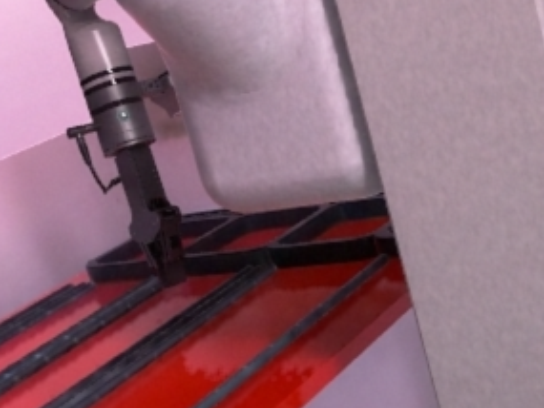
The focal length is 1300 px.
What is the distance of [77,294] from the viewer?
5.244ft

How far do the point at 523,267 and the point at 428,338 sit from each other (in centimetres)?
10.2

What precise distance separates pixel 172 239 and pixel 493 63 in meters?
0.51

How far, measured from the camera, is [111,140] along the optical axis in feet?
4.35

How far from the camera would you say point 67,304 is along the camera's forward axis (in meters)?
1.58

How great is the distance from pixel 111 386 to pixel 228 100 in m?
0.34

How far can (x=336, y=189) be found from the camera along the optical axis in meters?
1.02

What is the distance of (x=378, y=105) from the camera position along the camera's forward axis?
0.96 m

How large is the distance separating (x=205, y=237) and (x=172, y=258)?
32.5cm

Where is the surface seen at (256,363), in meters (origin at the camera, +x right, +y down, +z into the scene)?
(-0.014, 0.142, 1.173)

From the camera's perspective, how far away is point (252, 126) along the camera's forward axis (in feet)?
3.38

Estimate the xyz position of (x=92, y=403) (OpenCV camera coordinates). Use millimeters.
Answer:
(-163, 181, 1196)

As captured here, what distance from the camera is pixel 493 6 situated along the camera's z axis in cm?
89.6

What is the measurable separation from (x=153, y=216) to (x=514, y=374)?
462mm

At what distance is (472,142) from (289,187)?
16.7 cm

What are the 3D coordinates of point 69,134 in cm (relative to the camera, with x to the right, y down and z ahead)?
(-20.5, -7.1, 131.7)

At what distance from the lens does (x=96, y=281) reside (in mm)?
1642

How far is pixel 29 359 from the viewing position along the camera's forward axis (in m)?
1.36
